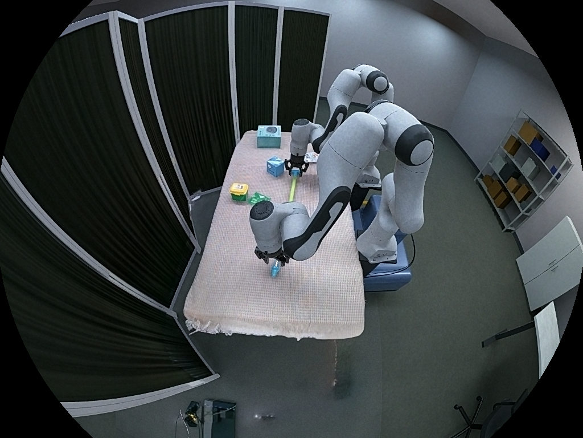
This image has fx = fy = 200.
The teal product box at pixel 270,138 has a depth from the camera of 1281 mm.
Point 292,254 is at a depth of 535 mm.
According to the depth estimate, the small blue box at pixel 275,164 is 1119 mm from the camera.
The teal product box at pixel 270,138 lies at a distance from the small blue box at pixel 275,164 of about 287 mm.
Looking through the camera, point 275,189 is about 1121 mm away.
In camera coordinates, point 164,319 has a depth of 1013 mm.
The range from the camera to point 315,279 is 831 mm.
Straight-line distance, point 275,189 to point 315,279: 544 mm.
